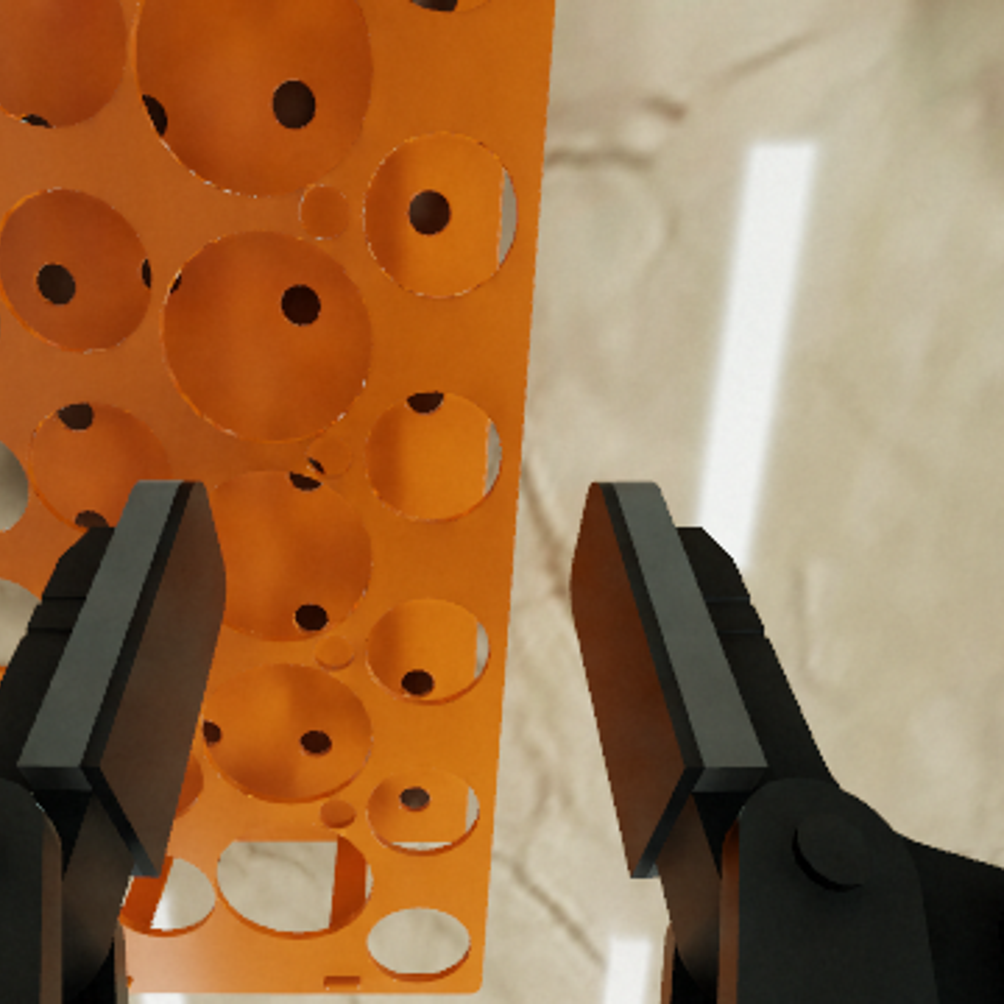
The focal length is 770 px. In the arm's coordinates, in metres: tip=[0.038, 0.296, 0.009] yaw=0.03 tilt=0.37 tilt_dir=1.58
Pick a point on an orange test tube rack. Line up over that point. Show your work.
Orange test tube rack: at (436, 313)
Going straight down, the gripper lands at: (397, 408)
Gap right in the picture: about 0.006 m
Gap up in the picture: about 0.025 m
Picture right, in the arm's axes = (cos(yaw), sin(yaw)) = (cos(0.03), sin(0.03)) = (1.000, 0.030)
Picture up, in the arm's axes = (-sin(yaw), cos(yaw)) = (-0.030, 1.000)
Move = gap right * picture right + gap up * picture up = 0.006 * (1.000, 0.030) + 0.025 * (-0.030, 1.000) = (0.005, 0.025) m
Target = tip + move = (0.038, 0.296) + (0.005, 0.025) = (0.043, 0.321) m
Distance to move = sqrt(0.005^2 + 0.025^2) = 0.025 m
Lined up before moving (within 0.02 m)? 0.025 >= 0.02, so no
